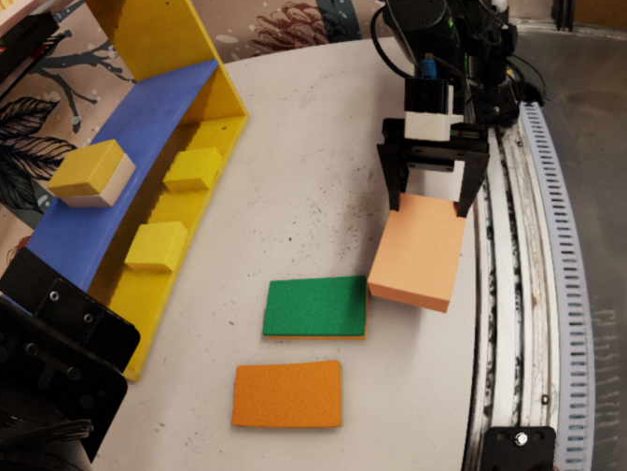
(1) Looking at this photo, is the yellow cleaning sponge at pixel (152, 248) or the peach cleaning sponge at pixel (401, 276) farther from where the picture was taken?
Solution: yellow cleaning sponge
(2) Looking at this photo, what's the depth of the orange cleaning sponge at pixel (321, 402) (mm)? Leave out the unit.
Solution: 326
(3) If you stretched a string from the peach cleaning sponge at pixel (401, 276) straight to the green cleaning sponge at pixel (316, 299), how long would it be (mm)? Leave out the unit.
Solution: 128
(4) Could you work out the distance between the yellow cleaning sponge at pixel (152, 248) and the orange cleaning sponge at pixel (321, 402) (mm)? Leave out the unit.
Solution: 322
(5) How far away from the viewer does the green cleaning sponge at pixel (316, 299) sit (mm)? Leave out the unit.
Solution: 390
